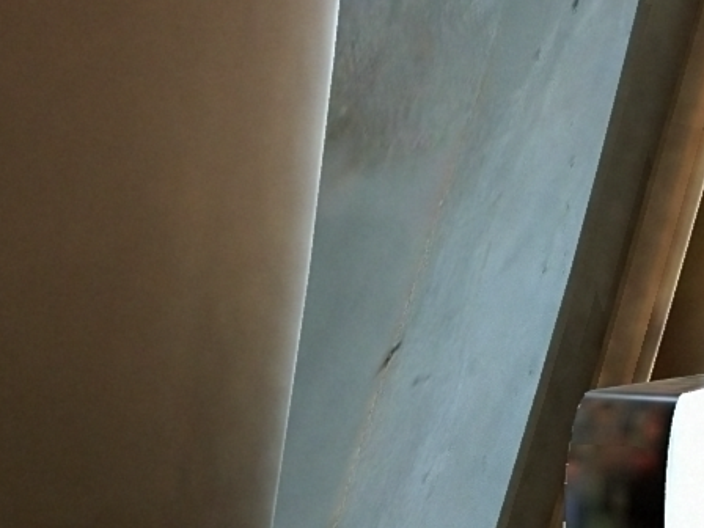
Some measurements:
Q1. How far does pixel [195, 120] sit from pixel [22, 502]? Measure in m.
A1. 0.025 meters

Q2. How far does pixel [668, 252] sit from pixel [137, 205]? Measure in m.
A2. 0.098 meters

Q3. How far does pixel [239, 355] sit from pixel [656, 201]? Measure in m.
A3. 0.085 meters

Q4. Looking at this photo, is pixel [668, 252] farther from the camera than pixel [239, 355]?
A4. yep

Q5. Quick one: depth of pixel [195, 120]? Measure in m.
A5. 0.083 meters

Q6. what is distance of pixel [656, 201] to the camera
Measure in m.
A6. 0.164 meters

